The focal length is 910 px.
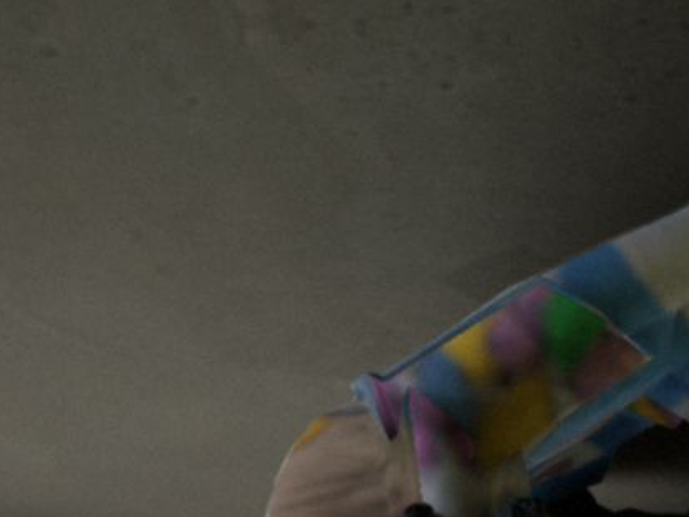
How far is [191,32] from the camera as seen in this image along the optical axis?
0.565 feet

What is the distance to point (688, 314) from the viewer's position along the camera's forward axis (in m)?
0.128

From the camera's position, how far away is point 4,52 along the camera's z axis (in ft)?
0.621

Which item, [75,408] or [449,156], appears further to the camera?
[75,408]

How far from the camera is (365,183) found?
0.213m

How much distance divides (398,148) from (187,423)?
29.5 centimetres

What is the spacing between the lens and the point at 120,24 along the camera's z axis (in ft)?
0.570

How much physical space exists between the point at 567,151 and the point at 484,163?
0.062ft

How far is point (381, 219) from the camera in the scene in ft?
0.748

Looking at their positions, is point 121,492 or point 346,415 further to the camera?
point 121,492

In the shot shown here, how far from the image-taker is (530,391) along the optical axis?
94mm

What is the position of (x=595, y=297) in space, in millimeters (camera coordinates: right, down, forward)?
(32, 5, 113)

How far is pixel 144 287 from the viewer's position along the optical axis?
29.7cm

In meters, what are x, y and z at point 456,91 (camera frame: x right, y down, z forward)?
(0.022, -0.032, 0.174)

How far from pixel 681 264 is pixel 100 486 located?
0.611 m

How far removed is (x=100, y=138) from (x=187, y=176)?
2.2cm

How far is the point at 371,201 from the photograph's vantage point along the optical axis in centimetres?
22.0

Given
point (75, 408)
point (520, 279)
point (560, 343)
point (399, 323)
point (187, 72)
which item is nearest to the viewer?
point (560, 343)

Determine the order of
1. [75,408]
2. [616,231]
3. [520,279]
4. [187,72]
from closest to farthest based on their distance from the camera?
[187,72] → [616,231] → [520,279] → [75,408]

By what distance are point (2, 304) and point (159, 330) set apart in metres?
0.054

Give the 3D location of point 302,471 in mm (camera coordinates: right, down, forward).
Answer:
(-4, 22, 97)

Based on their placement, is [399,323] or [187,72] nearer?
[187,72]

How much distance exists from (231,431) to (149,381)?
0.075m
